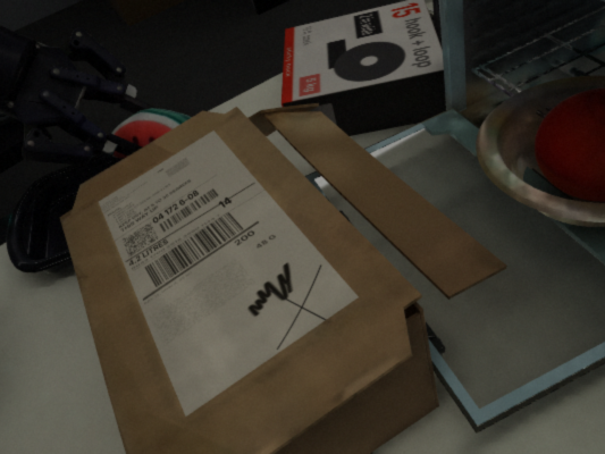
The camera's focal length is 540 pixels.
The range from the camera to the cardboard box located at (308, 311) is twenty-eight centimetres.
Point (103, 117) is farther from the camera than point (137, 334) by two hundred three centimetres.
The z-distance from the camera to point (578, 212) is thirty-two centimetres.
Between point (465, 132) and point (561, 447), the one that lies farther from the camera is point (465, 132).
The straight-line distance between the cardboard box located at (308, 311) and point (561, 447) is eighteen centimetres.
